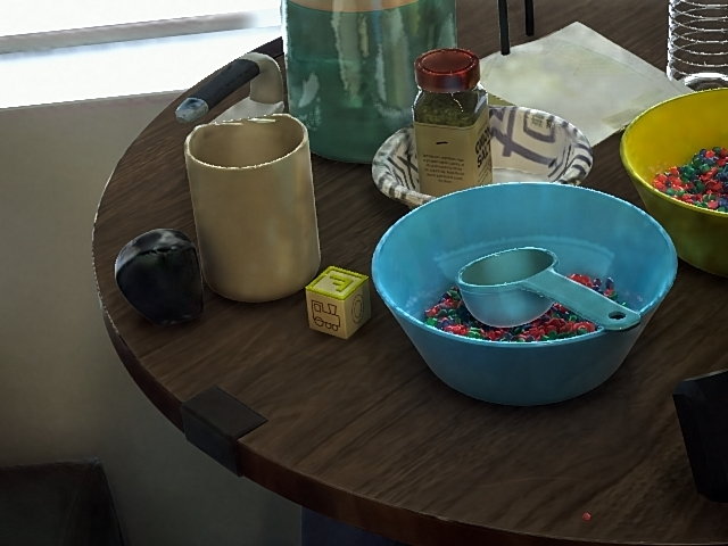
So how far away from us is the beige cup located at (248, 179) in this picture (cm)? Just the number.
94.2

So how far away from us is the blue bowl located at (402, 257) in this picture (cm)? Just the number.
93.6

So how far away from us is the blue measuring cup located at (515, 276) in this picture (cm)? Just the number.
94.8

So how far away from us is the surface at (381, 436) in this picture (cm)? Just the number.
87.6

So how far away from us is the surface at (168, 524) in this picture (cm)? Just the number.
207.3

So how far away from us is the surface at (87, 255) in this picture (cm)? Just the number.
183.6

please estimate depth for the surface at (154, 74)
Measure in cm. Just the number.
176.7

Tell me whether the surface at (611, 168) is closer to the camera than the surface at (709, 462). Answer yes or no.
No

